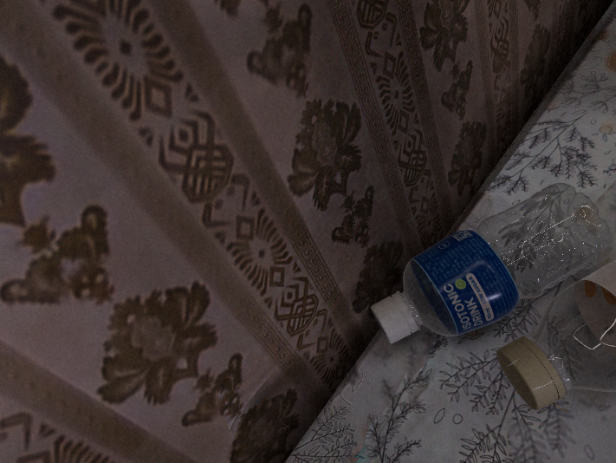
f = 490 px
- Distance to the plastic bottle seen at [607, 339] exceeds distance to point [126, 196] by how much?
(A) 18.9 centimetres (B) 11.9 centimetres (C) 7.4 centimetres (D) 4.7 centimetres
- C
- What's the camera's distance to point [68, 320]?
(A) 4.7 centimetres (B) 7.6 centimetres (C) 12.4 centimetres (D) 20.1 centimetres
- D
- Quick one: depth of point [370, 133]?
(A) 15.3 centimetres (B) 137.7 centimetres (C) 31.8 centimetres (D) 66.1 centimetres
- C
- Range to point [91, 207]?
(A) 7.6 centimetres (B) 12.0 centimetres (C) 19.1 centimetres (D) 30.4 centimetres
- C
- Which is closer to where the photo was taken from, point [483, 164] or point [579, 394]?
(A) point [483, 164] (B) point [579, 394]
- B
